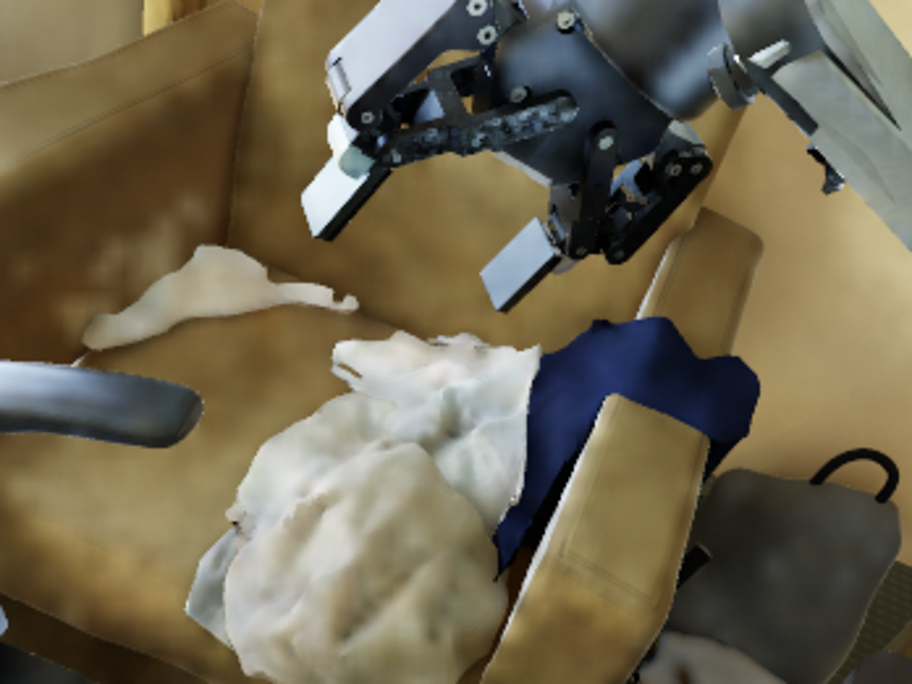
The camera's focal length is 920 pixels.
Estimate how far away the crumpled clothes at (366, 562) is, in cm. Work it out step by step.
Actual size ~ 27.5 cm
Edges: (236, 493), (495, 631)
Size in pixels = sqrt((495 - 236)**2 + (631 - 493)**2) = 293 px
Distance from the camera = focal length * actual size / size in pixels = 920 * 27.5 / 293 = 86.3 cm
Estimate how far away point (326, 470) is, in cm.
85.8
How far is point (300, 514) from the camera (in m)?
0.805
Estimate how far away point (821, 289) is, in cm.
129.5
